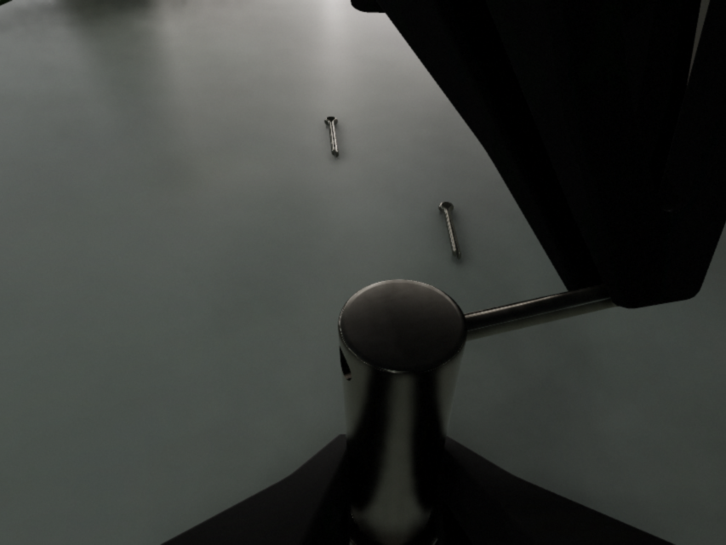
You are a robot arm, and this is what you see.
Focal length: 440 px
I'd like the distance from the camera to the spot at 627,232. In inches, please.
Roughly 2.6 inches
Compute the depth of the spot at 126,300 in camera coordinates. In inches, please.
Roughly 6.4 inches
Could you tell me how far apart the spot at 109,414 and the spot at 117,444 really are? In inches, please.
Roughly 0.4 inches
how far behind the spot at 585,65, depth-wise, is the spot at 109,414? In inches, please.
Roughly 2.7 inches
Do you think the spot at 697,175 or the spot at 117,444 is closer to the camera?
The spot at 697,175
